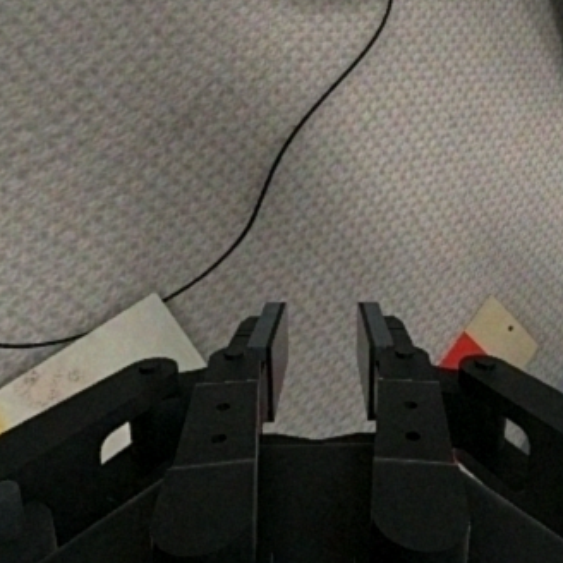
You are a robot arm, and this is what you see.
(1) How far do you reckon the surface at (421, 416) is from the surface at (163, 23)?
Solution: Somewhere around 30.4 cm.
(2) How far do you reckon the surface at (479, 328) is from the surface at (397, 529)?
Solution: Somewhere around 35.2 cm.
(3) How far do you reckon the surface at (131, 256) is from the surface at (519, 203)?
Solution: Somewhere around 31.4 cm.
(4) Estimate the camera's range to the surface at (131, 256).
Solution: That's 30.2 cm.
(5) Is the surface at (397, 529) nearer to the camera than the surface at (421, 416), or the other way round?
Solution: The surface at (397, 529), I think.
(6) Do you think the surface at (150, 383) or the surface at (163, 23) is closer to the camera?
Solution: The surface at (150, 383), it seems.
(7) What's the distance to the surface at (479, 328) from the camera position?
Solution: About 37.3 cm from the camera.
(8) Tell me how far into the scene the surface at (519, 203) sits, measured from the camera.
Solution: Estimated at 38.1 cm.
